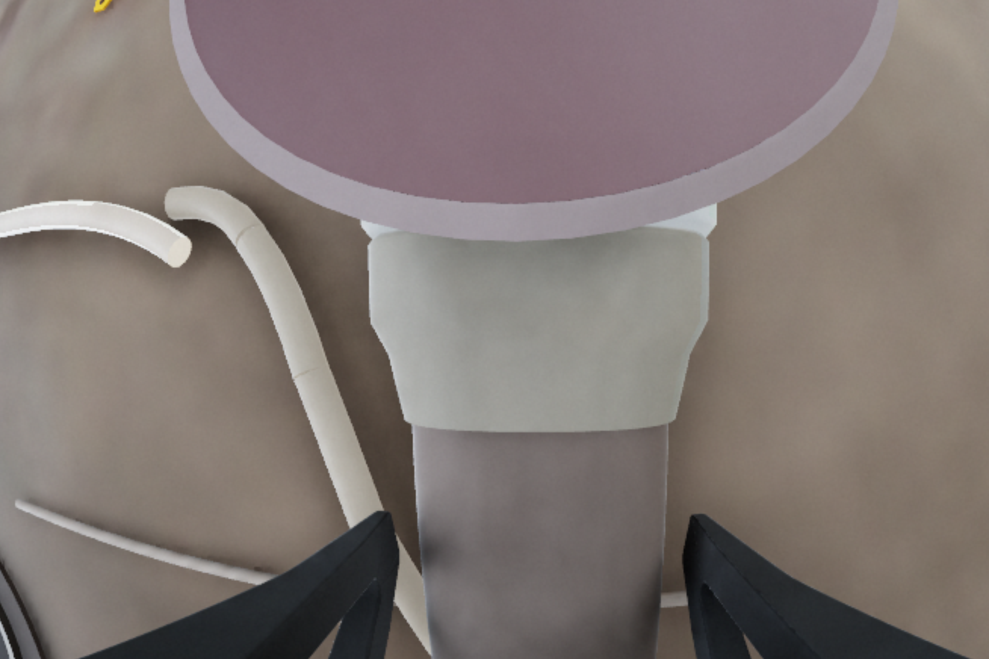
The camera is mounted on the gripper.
[request] Estimate the left/right move needed to align the gripper with point <699, 245>. A rough figure will do.
[reply] Right by 0.03m.
[request] Q: in the end effector's frame, how should the end effector translate to align with the long thin off-white cord @ <206, 566>? A rough figure will do.
[reply] Left by 0.10m, down by 0.03m.
[request] wrist view, how much up or down to line the jaws with point <699, 245>? A rough figure will do.
[reply] Up by 0.06m.
